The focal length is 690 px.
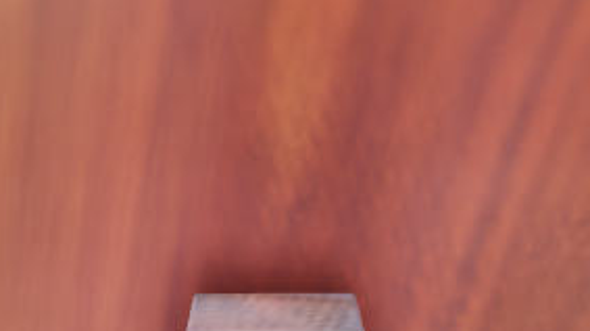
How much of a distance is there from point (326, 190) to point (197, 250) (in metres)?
0.03

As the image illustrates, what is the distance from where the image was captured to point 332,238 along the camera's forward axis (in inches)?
4.78

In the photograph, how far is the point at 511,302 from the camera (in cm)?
12.7

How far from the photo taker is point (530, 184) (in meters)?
0.12

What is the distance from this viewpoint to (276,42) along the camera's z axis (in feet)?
0.36

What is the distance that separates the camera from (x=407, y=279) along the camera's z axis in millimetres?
124

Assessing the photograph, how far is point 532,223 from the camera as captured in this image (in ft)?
0.40

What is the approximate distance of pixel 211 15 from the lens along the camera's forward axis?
109 mm

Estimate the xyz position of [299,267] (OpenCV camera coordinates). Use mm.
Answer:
(1, 18, 123)

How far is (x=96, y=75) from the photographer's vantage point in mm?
111

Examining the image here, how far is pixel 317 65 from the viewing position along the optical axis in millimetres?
112

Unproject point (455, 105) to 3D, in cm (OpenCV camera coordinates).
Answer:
(2.6, -1.0, 11.5)

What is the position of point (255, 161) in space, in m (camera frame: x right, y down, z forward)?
(-0.007, -0.001, 0.117)

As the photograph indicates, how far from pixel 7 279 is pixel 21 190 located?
18mm
